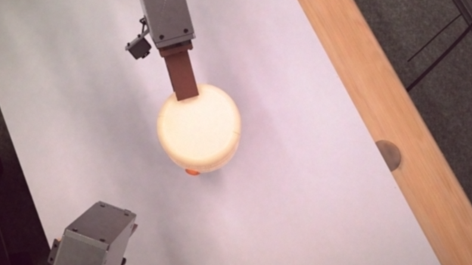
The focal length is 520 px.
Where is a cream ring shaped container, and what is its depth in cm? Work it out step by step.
Location: (196, 137)
Opposite edges: (161, 143), (239, 114)
Size in pixels = sqrt((239 - 161)^2 + (143 - 114)^2) = 83 px
Actual size ≈ 10.0 cm
Distance = focal length * actual size / size in pixels = 520 * 10.0 / 83 = 62.7 cm
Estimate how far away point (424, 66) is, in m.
1.556
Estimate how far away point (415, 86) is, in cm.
153.5
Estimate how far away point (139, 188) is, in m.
0.764
